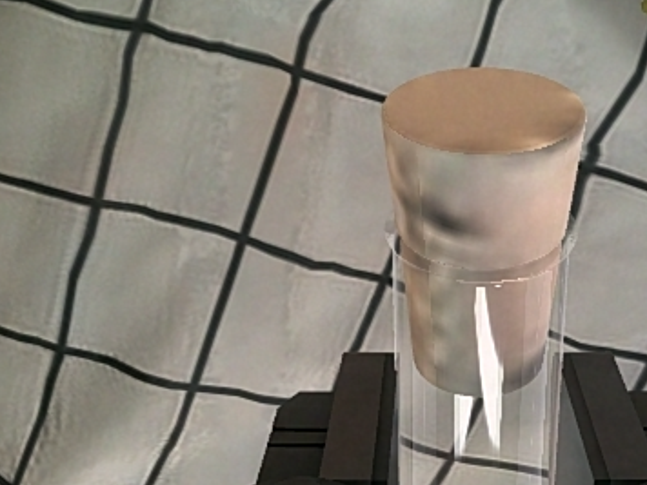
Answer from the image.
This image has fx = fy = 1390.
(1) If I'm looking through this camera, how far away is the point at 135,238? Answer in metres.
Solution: 0.356 m
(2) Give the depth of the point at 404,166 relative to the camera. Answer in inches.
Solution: 5.5 in
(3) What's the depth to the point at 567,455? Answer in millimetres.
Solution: 150 mm
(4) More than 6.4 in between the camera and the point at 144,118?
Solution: Yes
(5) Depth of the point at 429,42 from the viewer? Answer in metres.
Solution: 0.324 m
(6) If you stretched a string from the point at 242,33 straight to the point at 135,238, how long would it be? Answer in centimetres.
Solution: 6.3 cm
